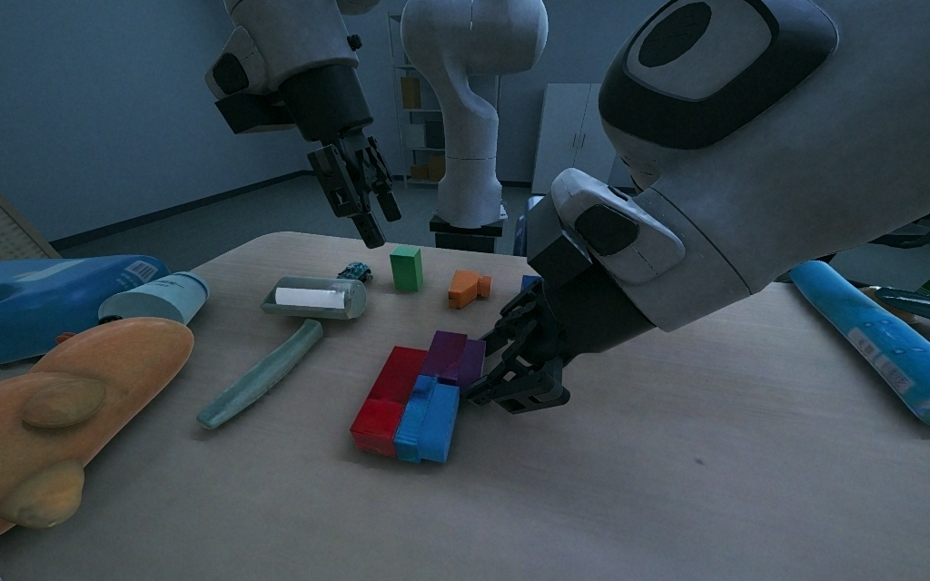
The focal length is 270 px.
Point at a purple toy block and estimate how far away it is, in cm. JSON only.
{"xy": [446, 360], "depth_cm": 27.1}
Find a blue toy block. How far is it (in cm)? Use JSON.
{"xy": [437, 422], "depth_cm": 22.0}
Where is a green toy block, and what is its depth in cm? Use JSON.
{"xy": [400, 257], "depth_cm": 39.5}
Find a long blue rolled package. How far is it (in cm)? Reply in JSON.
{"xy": [913, 361], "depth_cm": 27.1}
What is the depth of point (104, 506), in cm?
19.8
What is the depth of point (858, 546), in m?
0.18
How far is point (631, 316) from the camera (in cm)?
17.1
